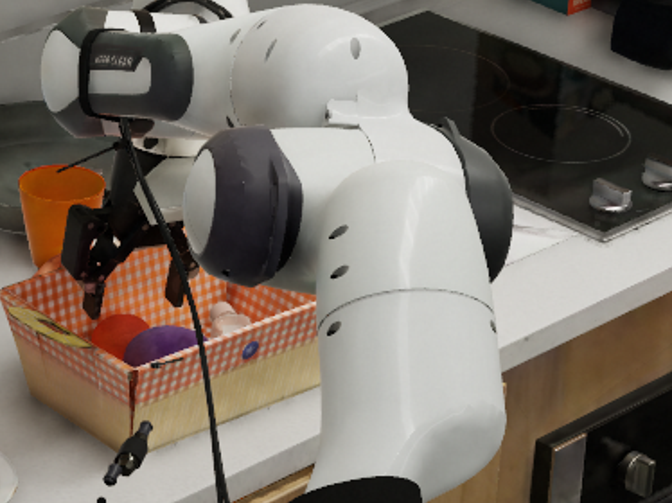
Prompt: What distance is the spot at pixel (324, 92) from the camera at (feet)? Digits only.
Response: 7

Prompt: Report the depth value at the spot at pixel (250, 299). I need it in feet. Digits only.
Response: 9

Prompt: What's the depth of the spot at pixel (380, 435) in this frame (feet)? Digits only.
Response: 6

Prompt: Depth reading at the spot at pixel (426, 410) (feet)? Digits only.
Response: 6

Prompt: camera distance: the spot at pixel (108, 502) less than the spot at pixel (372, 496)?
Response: no

